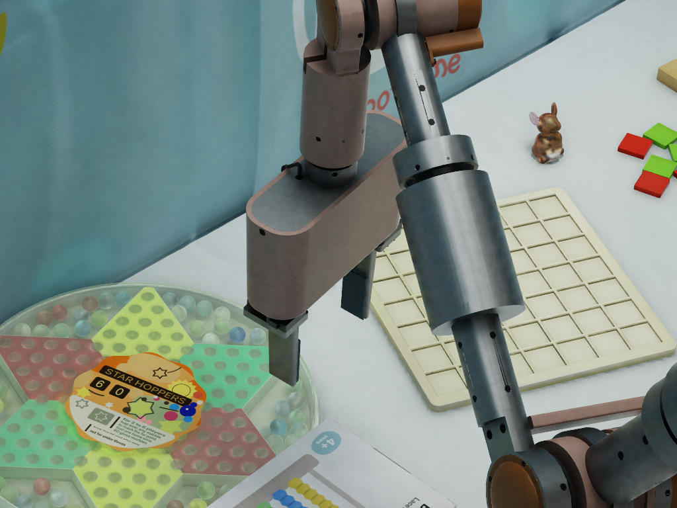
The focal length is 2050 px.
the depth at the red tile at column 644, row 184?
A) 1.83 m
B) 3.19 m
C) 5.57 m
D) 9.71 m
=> A)
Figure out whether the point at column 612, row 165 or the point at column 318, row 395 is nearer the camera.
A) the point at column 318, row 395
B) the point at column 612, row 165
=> A)
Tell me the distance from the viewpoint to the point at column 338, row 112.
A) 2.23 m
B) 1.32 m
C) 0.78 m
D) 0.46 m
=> B)
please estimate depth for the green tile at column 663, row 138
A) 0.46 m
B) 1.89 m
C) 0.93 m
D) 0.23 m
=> B)
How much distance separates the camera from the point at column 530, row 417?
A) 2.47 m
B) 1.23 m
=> B)
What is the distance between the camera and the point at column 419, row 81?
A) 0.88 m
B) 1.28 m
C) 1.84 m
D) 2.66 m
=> B)
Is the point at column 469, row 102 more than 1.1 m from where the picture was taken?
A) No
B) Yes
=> B)
